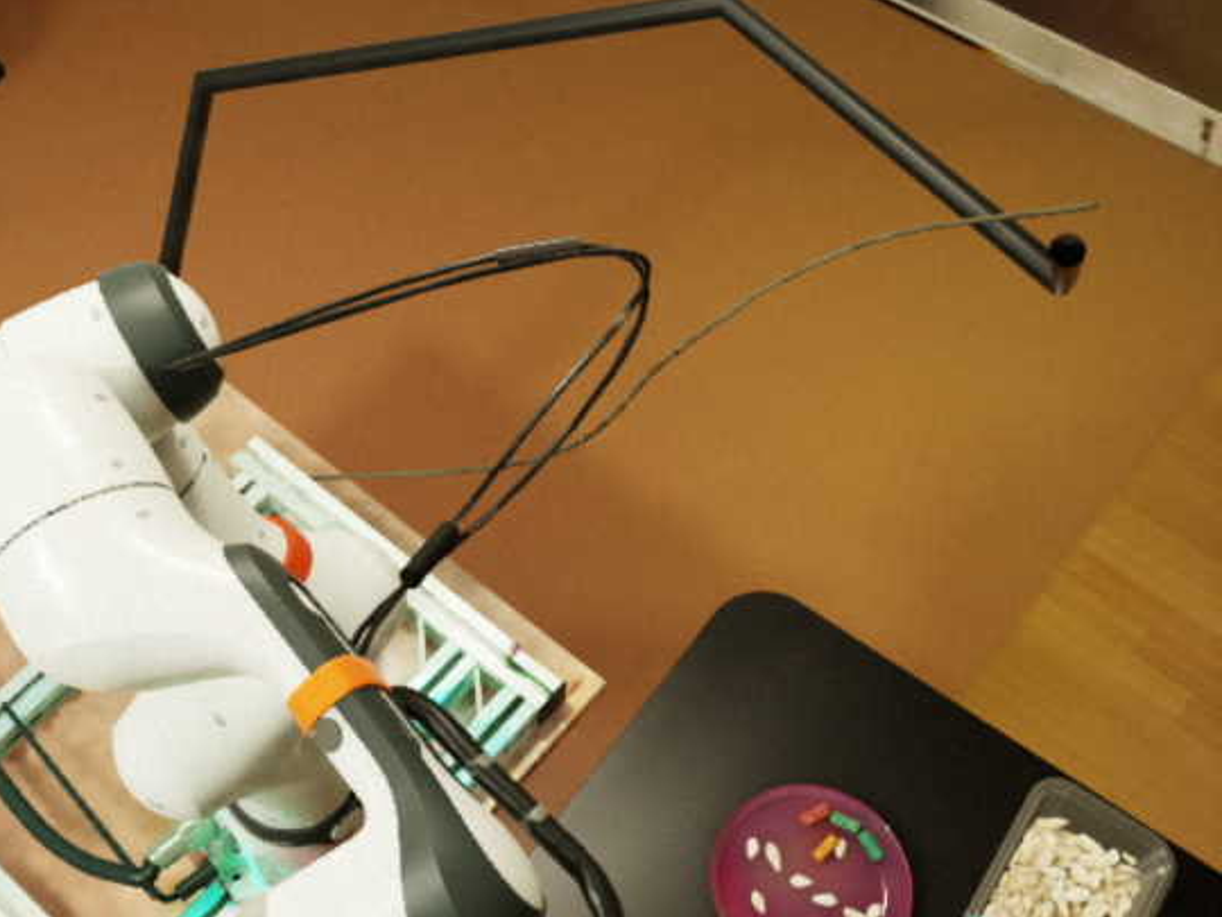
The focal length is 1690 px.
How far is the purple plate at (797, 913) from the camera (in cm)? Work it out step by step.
Physical size ≈ 18.8 cm
Opposite edges: (710, 884), (911, 884)
Size in pixels = 911 − 710 = 201 px
Depth = focal length × physical size ÷ size in pixels = 1690 × 18.8 ÷ 201 = 158.1 cm
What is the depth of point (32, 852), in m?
1.572
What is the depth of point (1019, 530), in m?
2.603
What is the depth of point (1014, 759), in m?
1.668
